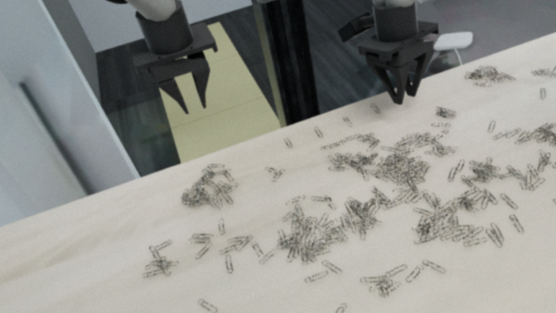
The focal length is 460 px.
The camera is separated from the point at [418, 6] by 57.7 inches.
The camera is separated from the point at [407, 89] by 27.6 inches.
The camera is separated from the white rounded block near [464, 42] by 49.2 inches.
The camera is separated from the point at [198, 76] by 23.5 inches.
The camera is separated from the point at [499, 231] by 20.7 inches.
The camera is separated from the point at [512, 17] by 52.3 inches.
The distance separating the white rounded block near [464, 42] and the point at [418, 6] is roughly 11.0 inches.
